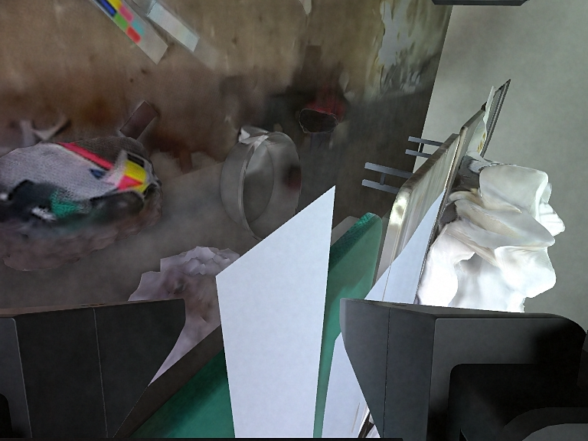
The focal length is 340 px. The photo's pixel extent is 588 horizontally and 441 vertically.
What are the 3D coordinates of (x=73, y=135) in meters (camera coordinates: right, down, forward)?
(-0.523, -0.201, 0.803)

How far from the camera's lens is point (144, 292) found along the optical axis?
101.0 centimetres

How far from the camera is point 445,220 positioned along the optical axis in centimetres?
81.9

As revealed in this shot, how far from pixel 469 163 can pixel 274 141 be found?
818 millimetres

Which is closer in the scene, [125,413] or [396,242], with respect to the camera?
[125,413]

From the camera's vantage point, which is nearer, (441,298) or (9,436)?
(9,436)

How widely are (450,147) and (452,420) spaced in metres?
0.599

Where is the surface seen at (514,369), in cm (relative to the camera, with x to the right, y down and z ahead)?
(4.0, 2.7, 6.1)

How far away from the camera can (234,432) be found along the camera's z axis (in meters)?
0.174

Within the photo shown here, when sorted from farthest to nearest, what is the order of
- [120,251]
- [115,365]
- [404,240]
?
[120,251] > [404,240] > [115,365]

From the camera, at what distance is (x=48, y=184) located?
0.717 m

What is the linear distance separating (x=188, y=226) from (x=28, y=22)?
0.703 metres

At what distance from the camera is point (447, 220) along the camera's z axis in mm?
817

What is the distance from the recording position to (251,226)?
151.6cm

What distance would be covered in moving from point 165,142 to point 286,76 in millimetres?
680

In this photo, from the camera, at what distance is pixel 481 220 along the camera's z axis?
73.8 centimetres

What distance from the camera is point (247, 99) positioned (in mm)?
1289
